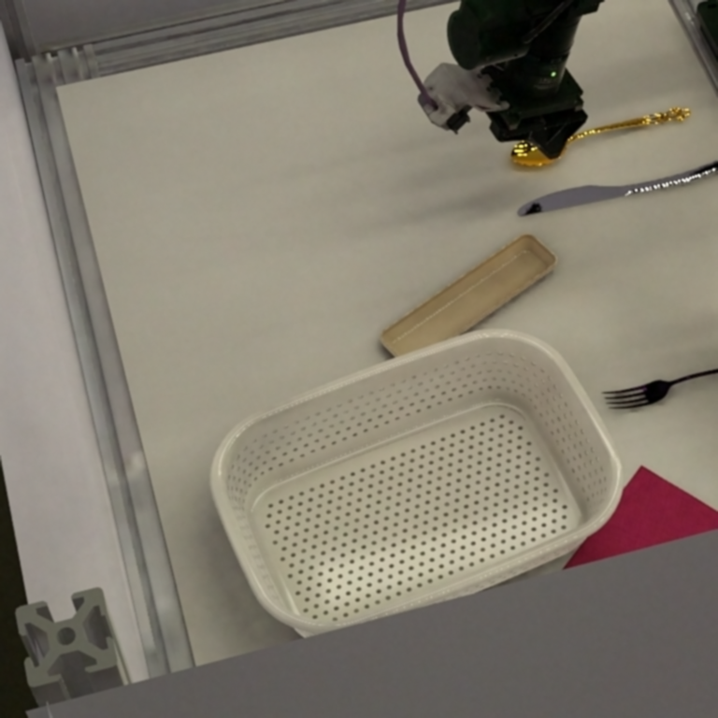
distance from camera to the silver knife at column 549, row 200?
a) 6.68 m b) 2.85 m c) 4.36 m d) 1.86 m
d
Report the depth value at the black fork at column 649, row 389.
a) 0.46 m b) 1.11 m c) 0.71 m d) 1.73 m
d
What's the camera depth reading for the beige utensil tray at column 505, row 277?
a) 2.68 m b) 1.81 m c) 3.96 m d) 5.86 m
b
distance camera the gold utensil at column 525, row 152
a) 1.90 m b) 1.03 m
a
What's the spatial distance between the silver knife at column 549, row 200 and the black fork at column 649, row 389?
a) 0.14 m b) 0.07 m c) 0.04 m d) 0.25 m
d
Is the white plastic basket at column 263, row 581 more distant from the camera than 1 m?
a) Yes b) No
a
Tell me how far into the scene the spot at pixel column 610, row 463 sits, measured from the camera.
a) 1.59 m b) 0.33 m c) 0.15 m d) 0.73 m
a
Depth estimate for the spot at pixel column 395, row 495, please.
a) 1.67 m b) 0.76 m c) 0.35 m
a
